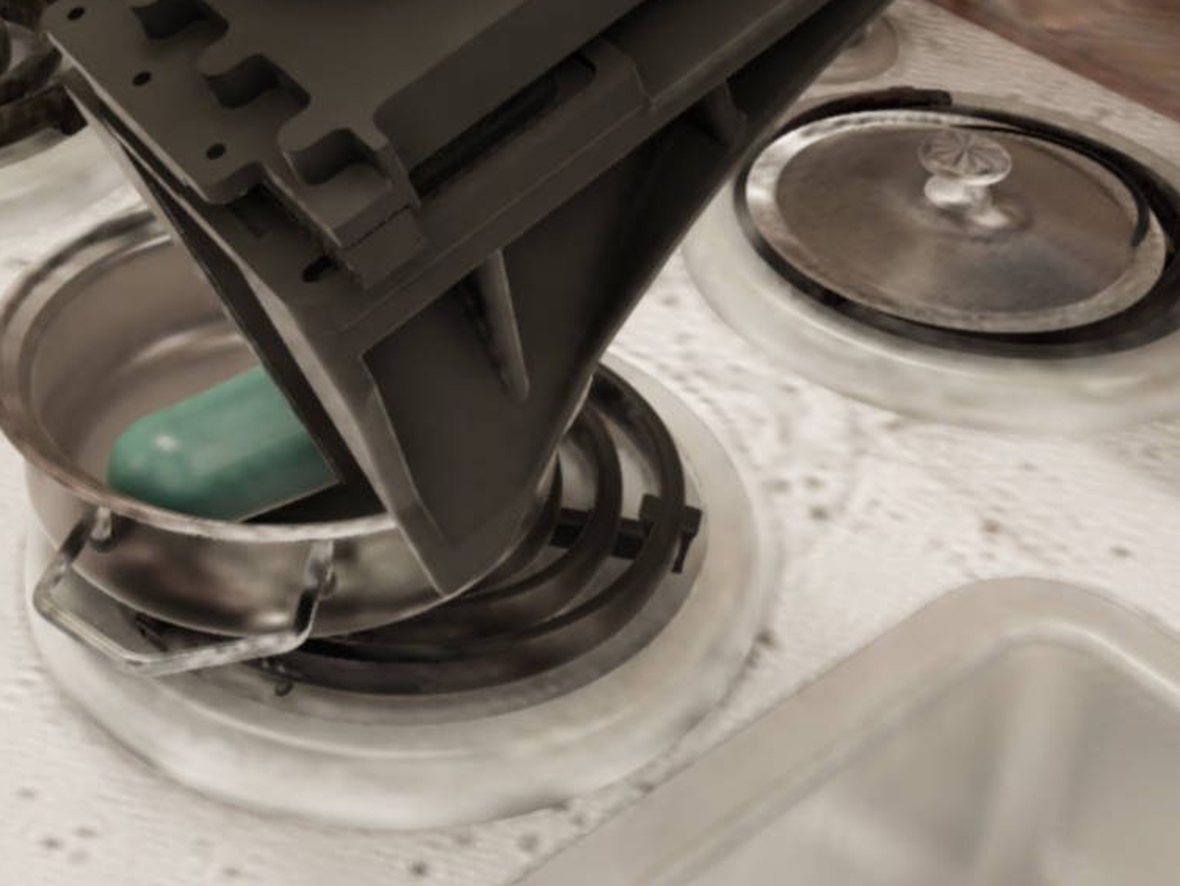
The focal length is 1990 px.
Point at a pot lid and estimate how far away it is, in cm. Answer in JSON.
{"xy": [1006, 234], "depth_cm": 43.6}
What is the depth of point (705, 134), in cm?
26.5
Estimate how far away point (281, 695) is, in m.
0.324
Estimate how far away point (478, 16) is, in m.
0.222
